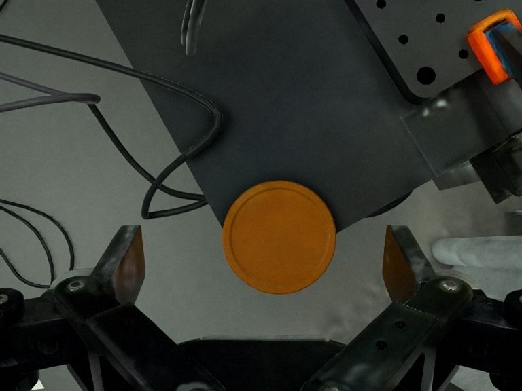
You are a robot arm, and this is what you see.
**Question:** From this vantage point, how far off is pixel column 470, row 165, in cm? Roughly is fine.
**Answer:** 41 centimeters

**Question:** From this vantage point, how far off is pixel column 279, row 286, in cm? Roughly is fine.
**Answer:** 30 centimeters

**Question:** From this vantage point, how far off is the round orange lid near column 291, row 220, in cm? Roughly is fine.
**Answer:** 30 centimeters

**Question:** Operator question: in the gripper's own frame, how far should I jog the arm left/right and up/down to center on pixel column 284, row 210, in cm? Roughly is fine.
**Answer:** right 1 centimeter; down 4 centimeters

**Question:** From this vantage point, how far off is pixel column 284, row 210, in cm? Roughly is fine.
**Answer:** 30 centimeters

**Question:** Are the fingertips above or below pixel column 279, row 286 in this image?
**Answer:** above

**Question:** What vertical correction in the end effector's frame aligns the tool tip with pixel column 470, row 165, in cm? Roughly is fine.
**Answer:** down 5 centimeters

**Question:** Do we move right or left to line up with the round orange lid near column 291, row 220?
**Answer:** right

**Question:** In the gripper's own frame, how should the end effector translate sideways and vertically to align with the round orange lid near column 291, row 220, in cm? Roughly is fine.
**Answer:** right 2 centimeters; down 4 centimeters

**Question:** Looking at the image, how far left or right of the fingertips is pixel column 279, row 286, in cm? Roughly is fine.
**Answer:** right 1 centimeter

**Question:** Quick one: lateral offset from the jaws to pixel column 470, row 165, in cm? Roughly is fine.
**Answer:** right 17 centimeters

